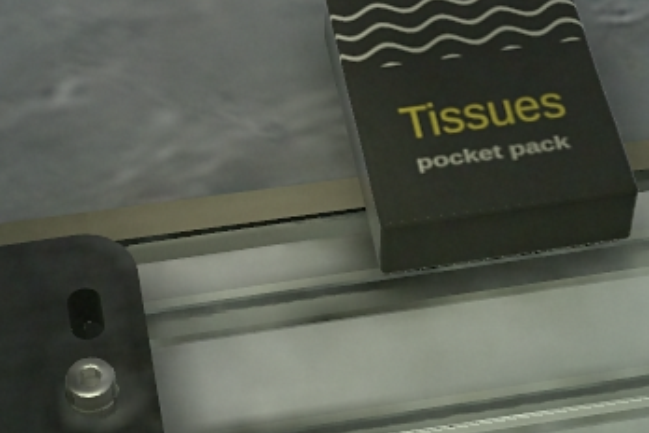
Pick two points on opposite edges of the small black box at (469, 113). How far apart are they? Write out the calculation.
Real size ≈ 4.8 cm
Opposite edges: (346, 132), (605, 94)
Size in the image = √((605 - 346)² + (132 - 94)²) = 262 px
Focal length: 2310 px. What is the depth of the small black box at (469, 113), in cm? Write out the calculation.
Depth = focal length · real size / size in the image = 2310 · 4.8 / 262 = 42.3 cm
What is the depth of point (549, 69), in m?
0.43
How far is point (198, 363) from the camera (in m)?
0.41
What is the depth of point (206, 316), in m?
0.43
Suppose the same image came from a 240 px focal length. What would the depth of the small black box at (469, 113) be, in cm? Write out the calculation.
Depth = focal length · real size / size in the image = 240 · 4.8 / 262 = 4.4 cm
